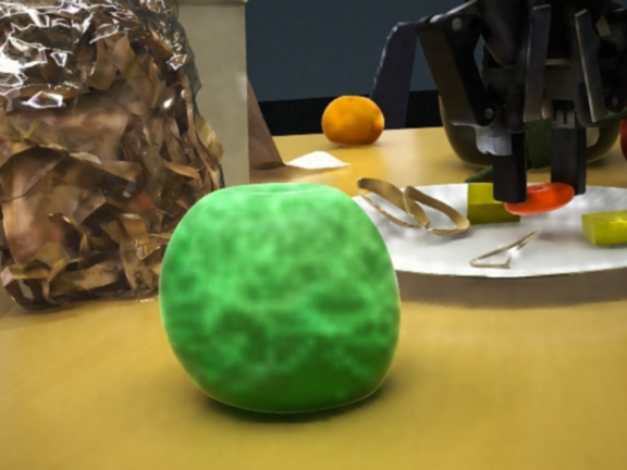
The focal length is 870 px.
**Question:** Along the viewing direction, how far away is the brown rubber bands located at (381, 185) in cm? Digits only.
**Answer:** 53.6

**Question:** In this image, which is closer: the green apple located at (271, 279) or the orange disc located at (542, 196)?
**Answer:** green apple

**Question:** dist the orange fruit located at (346, 110) to the brown rubber bands located at (381, 185) in cm? Digits only.
**Answer:** 50.0

**Question:** How far into the scene is the orange fruit located at (346, 110), counting from the camera in cm? Digits only.
**Answer:** 102.3

**Question:** Which is closer: the surface at (505, 81), the surface at (321, 273)?
**Answer:** surface at (321, 273)

**Question:** Next: the surface at (356, 144) or the surface at (526, 422), which is closer to the camera?
**Answer:** surface at (526, 422)

**Question:** What is the distance between the camera and the surface at (196, 325) in cm? Digits only.
**Answer:** 26.4

